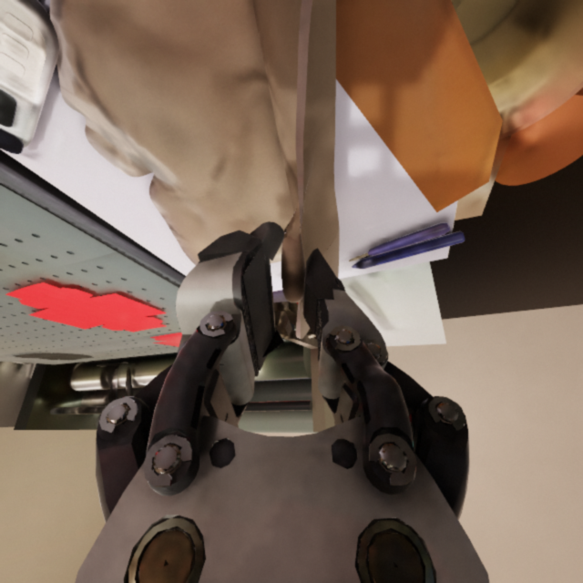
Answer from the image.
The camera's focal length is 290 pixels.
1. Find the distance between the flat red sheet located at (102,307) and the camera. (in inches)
16.6 in
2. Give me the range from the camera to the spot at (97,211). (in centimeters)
23.7 cm
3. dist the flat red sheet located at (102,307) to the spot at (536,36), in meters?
1.041 m
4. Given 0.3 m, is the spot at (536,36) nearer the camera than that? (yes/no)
No
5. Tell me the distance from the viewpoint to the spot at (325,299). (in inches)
4.1 in
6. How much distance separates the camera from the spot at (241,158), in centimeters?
18.0 cm
